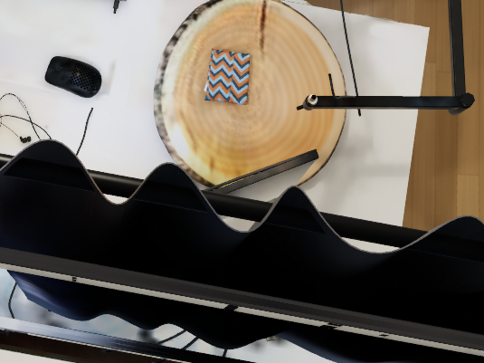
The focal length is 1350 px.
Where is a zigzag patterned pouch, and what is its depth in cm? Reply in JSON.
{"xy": [229, 81], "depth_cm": 262.3}
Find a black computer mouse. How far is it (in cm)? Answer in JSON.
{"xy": [61, 73], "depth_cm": 267.2}
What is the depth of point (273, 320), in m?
1.766
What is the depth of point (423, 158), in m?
3.459
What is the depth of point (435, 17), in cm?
354.6
